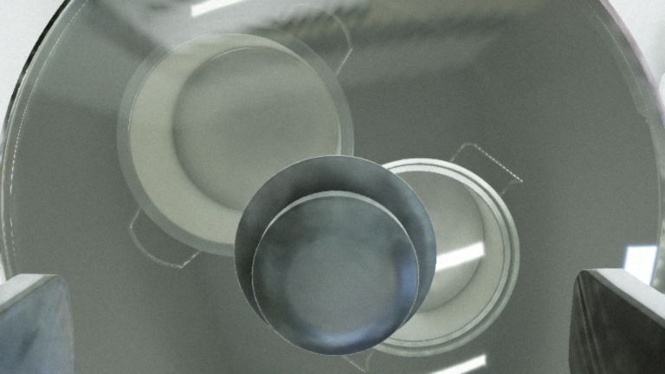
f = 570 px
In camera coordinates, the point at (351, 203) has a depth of 15.6 cm.
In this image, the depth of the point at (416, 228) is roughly 17.9 cm.
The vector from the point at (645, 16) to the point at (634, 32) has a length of 0.9 cm.
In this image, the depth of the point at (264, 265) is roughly 15.8 cm.
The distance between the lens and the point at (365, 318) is 15.8 cm.
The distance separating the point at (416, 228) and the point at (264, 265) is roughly 5.0 cm.
